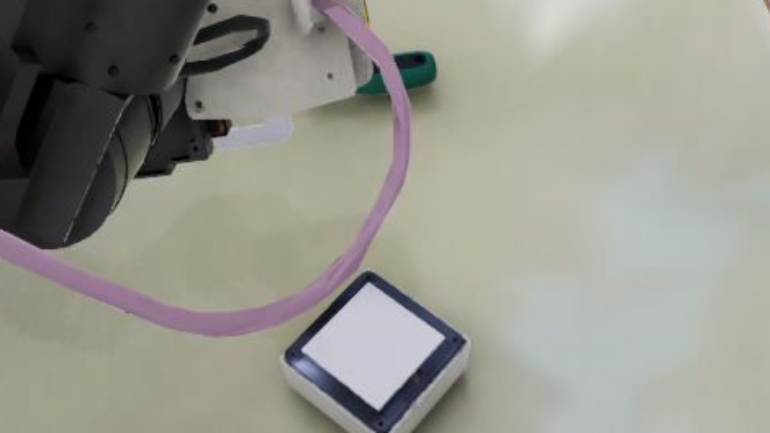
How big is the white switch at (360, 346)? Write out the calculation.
Real span ≈ 9.1 cm
Edges: (319, 314), (434, 405)
Span in pixels = sqrt((434 - 319)^2 + (405 - 314)^2) = 147 px
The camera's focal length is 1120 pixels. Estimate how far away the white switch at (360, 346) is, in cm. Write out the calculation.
Distance from the camera = focal length * real span / span in pixels = 1120 * 9.1 / 147 = 69.3 cm
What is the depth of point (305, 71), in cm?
45.0
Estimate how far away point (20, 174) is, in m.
0.326
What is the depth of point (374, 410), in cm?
66.2
